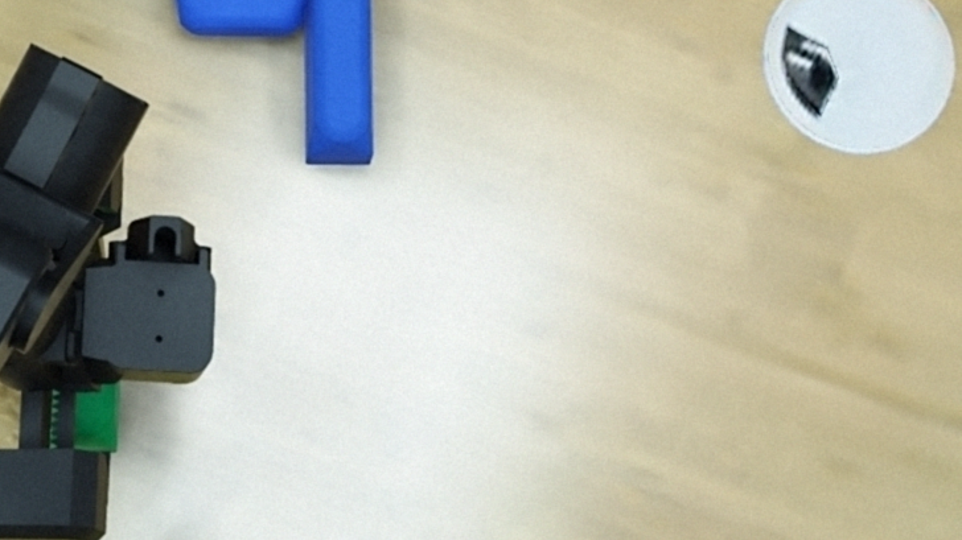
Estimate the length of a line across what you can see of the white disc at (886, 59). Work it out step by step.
Real size ~ 8.9 cm
Opposite edges: (769, 59), (950, 59)
Size in pixels = 950 - 769 = 181 px
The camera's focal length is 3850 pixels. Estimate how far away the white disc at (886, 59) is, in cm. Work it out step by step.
Depth = focal length * real size / size in pixels = 3850 * 8.9 / 181 = 189.3 cm
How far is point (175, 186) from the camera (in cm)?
184.6
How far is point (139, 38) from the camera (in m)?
1.864
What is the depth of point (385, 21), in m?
1.873
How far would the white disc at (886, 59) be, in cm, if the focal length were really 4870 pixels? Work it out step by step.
Depth = focal length * real size / size in pixels = 4870 * 8.9 / 181 = 239.5 cm
